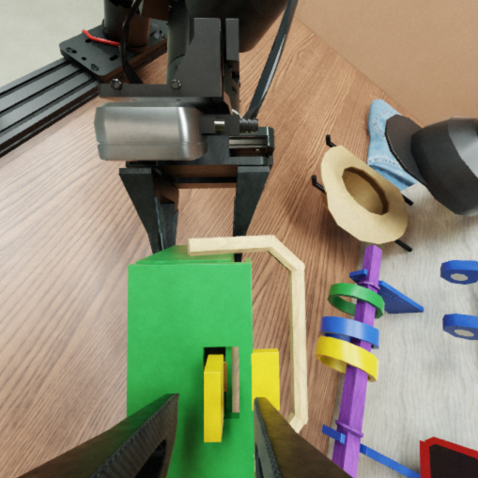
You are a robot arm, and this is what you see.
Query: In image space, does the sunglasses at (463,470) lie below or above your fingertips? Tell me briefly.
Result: The sunglasses at (463,470) appears below the fingertips in the picture.
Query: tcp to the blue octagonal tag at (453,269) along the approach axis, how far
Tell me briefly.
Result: Something like 13.3 centimetres.
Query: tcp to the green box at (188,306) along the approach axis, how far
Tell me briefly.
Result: Something like 1.8 centimetres.
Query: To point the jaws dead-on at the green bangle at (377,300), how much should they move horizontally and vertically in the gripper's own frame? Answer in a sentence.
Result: Move 15.8 centimetres to the right and 1.5 centimetres down.
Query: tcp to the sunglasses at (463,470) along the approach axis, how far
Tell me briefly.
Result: Something like 7.2 centimetres.
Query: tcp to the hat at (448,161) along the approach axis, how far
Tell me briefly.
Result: Something like 15.6 centimetres.
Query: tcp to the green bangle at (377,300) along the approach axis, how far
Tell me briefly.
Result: Something like 18.2 centimetres.
